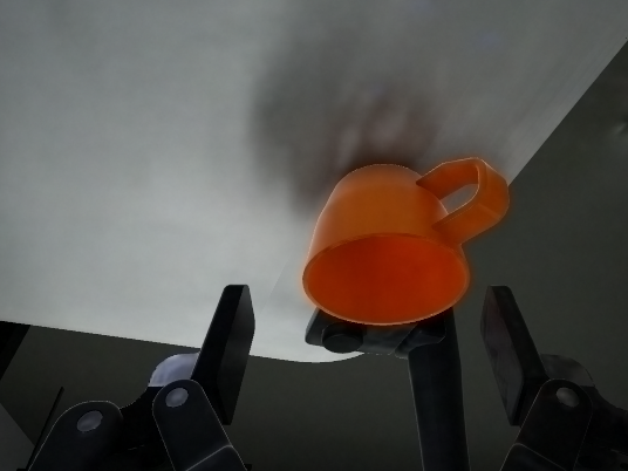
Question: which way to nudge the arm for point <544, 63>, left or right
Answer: Right

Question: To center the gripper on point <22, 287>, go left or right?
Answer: Left

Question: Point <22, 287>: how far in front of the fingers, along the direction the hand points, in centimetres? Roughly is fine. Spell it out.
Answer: Five centimetres

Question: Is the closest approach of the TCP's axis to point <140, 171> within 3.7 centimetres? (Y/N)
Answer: N

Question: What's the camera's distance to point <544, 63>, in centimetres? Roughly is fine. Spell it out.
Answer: Thirteen centimetres

